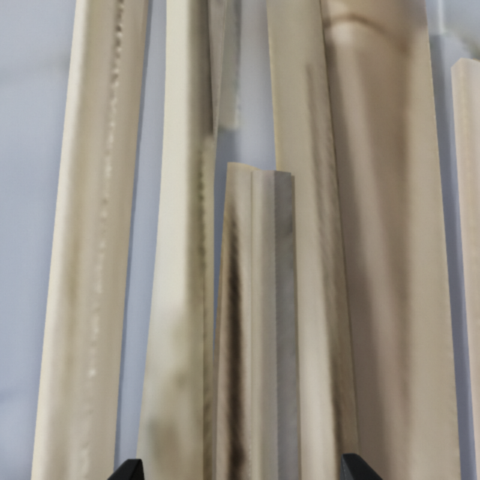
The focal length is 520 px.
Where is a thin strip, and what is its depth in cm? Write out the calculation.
Pixel: (265, 295)
Edges: (251, 325), (294, 325)
Size in the image = 294 − 251 = 43 px
Actual size ≈ 1.1 cm
Distance from the camera = focal length × actual size ÷ size in the image = 520 × 1.1 ÷ 43 = 13.3 cm
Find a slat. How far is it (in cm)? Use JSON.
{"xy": [235, 288], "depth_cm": 13.1}
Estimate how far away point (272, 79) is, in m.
0.15
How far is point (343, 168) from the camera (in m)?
0.14
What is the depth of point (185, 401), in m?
0.12
